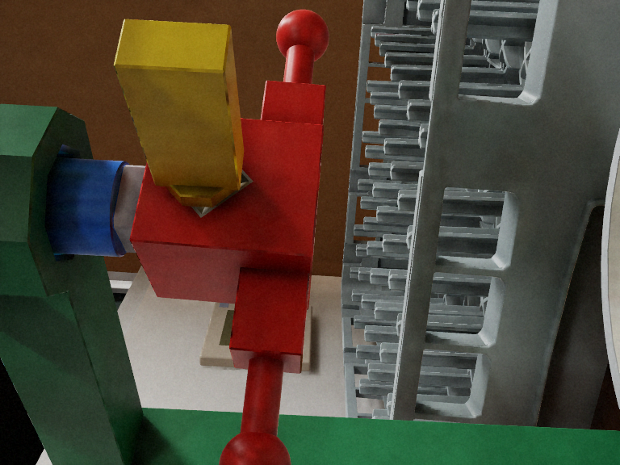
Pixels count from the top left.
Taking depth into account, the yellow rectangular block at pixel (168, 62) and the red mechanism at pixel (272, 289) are 4 centimetres apart.
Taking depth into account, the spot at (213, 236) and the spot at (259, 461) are 4 centimetres apart.
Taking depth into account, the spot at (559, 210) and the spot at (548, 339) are 6 centimetres apart.
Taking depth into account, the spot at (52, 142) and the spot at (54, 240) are 2 centimetres apart.
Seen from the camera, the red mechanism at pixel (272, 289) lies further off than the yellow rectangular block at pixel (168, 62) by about 3 centimetres.
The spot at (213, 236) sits 11 centimetres from the camera.
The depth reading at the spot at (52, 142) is 12 centimetres.
